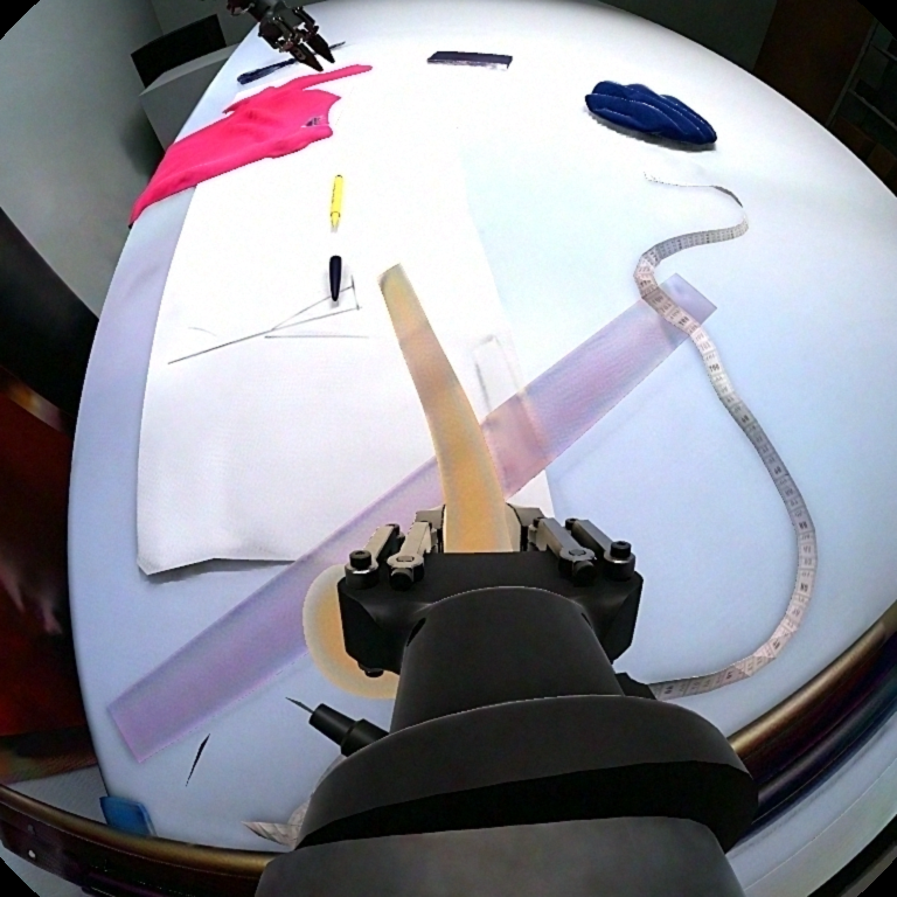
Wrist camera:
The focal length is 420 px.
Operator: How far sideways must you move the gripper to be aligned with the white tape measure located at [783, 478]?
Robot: right by 0.249 m
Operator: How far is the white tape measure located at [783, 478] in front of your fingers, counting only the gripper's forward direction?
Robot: 0.029 m
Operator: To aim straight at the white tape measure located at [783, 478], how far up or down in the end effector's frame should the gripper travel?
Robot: up by 0.007 m
